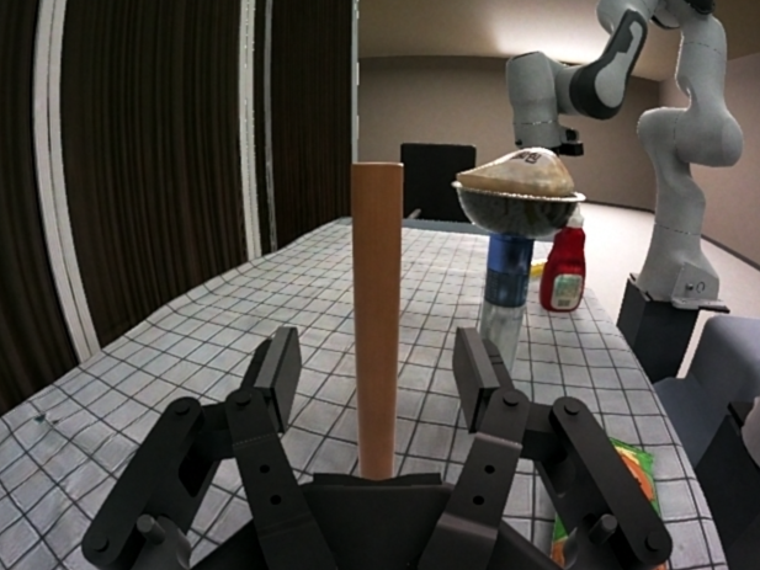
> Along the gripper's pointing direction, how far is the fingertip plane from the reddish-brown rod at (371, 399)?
4.5 cm more.
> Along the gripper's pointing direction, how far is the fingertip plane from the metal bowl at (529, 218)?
17.2 cm more.
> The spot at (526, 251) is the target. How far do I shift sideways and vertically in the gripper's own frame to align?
The gripper should go 14.3 cm right and 4.0 cm down.
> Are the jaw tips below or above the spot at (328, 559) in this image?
The jaw tips appear above the spot at (328, 559) in the image.
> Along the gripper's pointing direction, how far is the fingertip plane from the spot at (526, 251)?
19.9 cm more.
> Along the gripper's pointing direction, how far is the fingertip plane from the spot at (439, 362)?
22.9 cm more.
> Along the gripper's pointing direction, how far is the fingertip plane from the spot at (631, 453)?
3.7 cm more.
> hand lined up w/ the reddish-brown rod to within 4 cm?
No
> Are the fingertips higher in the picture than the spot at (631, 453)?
Yes.
